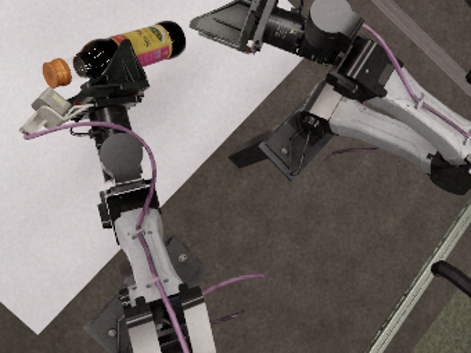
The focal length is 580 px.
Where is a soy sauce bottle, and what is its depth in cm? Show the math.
Location: (165, 42)
Edges: (43, 73), (185, 35)
Size in pixels = sqrt((185 - 43)**2 + (73 - 35)**2) = 147 px
Physical size ~ 23.8 cm
Depth = focal length * physical size / size in pixels = 580 * 23.8 / 147 = 93.9 cm
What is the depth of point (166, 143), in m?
1.110
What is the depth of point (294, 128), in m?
1.162
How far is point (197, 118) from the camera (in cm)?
113.3
